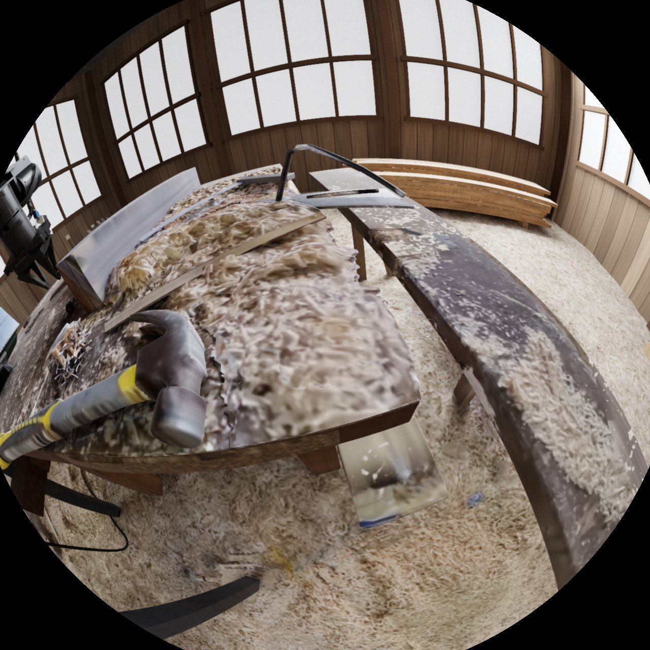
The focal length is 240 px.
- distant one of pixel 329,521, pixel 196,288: pixel 329,521
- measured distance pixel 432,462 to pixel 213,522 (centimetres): 70
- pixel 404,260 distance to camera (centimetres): 43
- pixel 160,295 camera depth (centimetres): 22
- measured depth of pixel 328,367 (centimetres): 14
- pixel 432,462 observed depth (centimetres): 22
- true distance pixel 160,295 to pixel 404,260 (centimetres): 40
